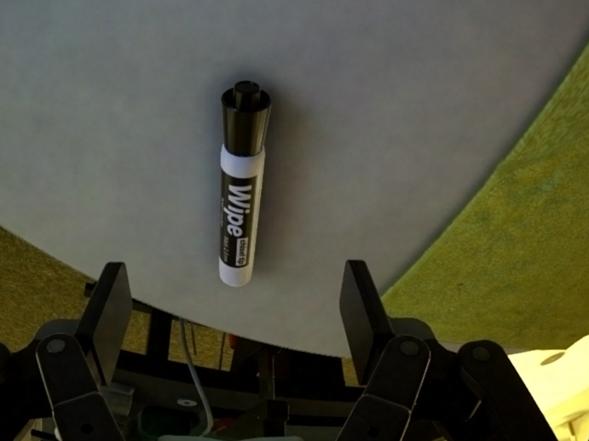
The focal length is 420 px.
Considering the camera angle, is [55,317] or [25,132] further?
[55,317]

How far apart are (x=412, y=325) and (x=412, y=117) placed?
10.4 cm

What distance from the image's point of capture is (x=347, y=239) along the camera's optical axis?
0.788ft

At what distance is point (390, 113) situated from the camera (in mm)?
179

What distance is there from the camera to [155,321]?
4.832 ft

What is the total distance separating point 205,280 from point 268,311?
0.06 m

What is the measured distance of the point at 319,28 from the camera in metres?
0.15

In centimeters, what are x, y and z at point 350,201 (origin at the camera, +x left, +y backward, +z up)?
(-2.9, -21.7, 1.0)

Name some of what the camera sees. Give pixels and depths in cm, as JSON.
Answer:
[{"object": "light grey cord", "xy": [193, 375], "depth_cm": 33.4}, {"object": "dry-erase marker", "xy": [247, 185], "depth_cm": 17.6}]

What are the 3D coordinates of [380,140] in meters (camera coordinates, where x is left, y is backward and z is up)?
(-0.040, -0.190, 0.037)

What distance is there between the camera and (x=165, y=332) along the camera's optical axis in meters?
1.47

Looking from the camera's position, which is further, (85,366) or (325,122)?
(325,122)

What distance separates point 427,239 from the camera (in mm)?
249

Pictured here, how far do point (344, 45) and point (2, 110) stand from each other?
0.506 feet

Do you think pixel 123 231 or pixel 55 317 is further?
pixel 55 317

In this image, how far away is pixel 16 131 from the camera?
16.3cm

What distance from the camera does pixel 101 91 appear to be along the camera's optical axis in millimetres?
155

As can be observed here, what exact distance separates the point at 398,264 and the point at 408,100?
0.12 meters
